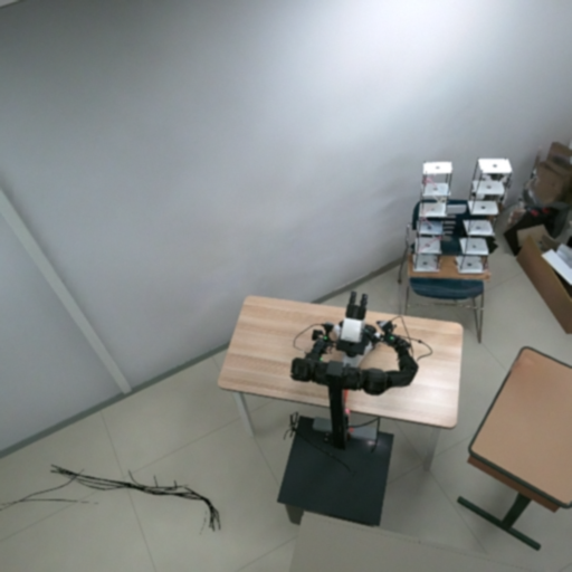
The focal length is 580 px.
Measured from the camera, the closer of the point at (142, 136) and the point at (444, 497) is the point at (142, 136).
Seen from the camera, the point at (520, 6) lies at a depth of 3.1 m.
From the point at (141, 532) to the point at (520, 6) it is 3.5 m.
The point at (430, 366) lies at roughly 3.0 m from the camera.
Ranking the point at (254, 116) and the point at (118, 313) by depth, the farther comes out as the point at (118, 313).
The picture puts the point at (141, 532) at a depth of 3.3 m.
